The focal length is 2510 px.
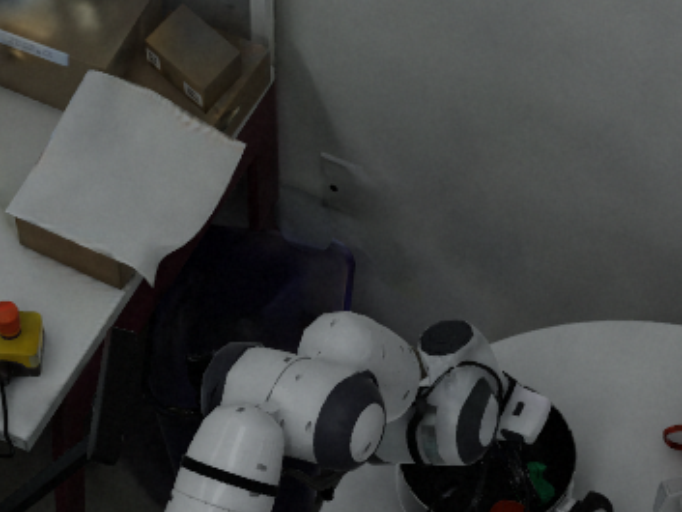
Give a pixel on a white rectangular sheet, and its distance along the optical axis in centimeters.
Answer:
(124, 170), 364.4 centimeters

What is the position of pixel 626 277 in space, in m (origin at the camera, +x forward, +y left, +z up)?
(3.960, -0.452, -0.034)

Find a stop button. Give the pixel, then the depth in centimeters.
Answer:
[6, 352], 350.7 centimeters

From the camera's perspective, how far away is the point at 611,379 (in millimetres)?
3560

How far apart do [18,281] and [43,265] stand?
0.045 metres

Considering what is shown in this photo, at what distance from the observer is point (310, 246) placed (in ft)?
13.535

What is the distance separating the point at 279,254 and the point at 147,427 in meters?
0.433

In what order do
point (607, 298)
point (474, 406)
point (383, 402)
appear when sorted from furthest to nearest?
point (607, 298)
point (474, 406)
point (383, 402)

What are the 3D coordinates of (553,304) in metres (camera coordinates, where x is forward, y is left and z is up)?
(4.109, -0.348, -0.079)

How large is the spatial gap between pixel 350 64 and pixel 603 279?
53.6cm

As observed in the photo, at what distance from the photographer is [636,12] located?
11.434 feet

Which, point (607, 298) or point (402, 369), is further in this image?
point (607, 298)

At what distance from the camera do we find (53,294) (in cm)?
363.3

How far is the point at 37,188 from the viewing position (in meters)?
3.630

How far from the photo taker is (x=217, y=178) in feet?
12.032

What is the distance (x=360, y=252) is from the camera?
425.5cm

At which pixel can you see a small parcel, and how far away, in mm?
(207, 66), 3718 mm

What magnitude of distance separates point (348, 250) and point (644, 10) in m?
0.840

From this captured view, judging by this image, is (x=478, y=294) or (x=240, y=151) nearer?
(x=240, y=151)

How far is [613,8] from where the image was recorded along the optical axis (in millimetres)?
3501
